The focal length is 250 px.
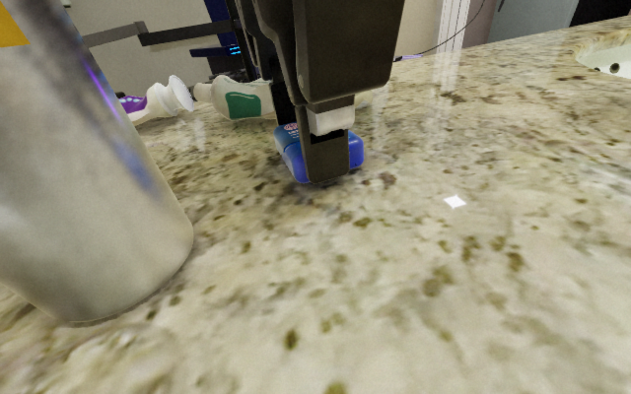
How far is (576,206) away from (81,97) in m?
0.162

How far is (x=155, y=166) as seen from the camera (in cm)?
8.7

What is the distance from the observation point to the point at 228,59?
35.65 inches

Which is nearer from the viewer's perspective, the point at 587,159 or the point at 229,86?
the point at 587,159

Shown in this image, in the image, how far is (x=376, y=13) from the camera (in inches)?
2.42

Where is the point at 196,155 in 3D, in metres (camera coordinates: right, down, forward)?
(-0.087, -0.031, 0.181)

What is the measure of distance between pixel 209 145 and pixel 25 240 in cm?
14.4

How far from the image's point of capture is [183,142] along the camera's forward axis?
0.207 metres

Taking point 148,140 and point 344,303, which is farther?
point 148,140

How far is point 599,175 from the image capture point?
0.344 ft

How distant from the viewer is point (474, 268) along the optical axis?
3.08 inches

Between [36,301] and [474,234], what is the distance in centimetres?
14.0

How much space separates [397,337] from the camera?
0.065 meters

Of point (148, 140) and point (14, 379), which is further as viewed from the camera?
point (148, 140)

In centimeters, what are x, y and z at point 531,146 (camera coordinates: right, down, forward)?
(11.4, -2.7, 13.0)

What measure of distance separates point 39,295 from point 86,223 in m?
0.027

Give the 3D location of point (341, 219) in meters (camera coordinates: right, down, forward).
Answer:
(0.011, 0.009, 0.105)

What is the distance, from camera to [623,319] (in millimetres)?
62

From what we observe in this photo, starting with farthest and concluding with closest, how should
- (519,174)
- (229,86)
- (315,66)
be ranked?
(229,86), (519,174), (315,66)

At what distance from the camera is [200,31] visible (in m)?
0.599

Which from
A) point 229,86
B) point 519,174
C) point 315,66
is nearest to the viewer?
point 315,66

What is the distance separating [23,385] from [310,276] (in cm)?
8.4

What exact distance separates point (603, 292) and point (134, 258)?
0.135m
